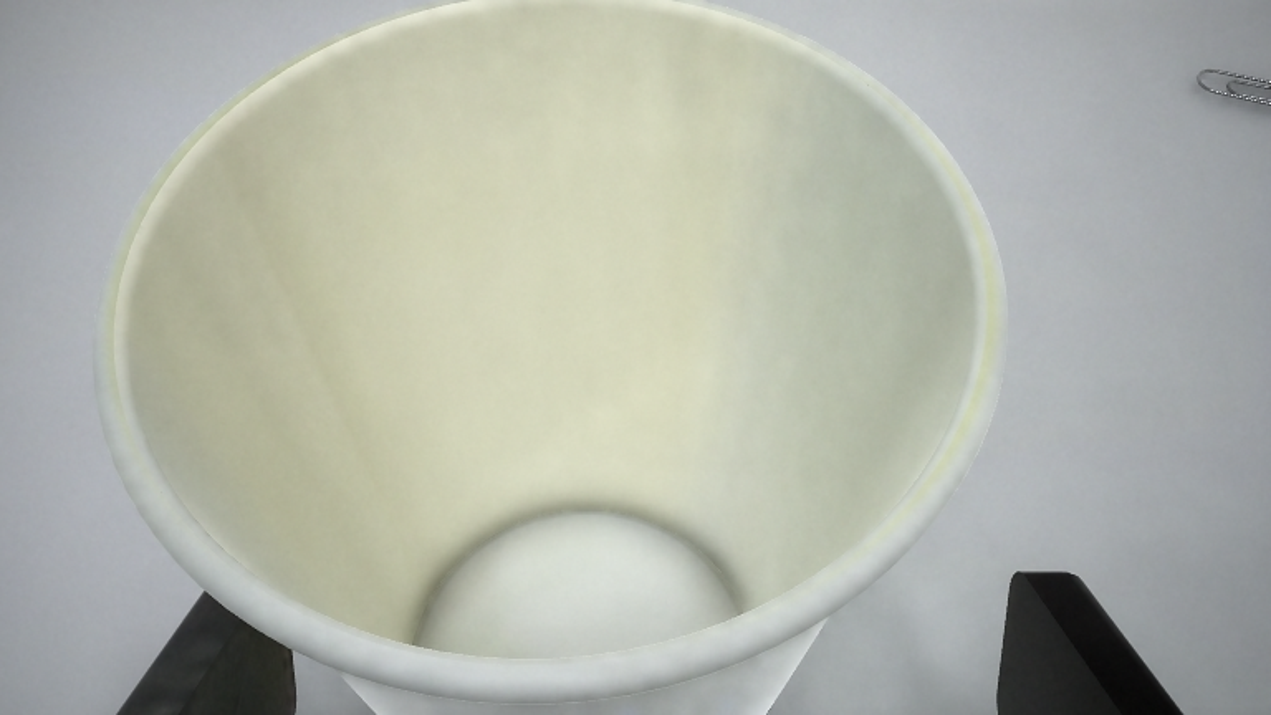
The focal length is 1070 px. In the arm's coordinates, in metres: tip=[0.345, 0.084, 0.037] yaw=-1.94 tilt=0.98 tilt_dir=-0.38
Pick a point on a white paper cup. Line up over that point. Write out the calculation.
White paper cup: at (767, 316)
Spot straight below the gripper: (642, 712)
Offset right in the picture: about 0.017 m
Offset up in the picture: about 0.034 m
Picture right, in the arm's axes = (cos(yaw), sin(yaw)) = (cos(-1.94), sin(-1.94)) = (-0.361, -0.933)
Picture up, in the arm's axes = (-sin(yaw), cos(yaw)) = (0.933, -0.361)
Move = offset right * picture right + offset up * picture up = 0.017 * (-0.361, -0.933) + 0.034 * (0.933, -0.361) = (0.026, -0.028) m
New position = tip + move = (0.345, 0.084) + (0.026, -0.028) = (0.371, 0.056) m
Length of the move = sqrt(0.026^2 + (-0.028)^2) = 0.038 m
Lined up before moving (within 0.02 m)? 0.038 >= 0.02, so no
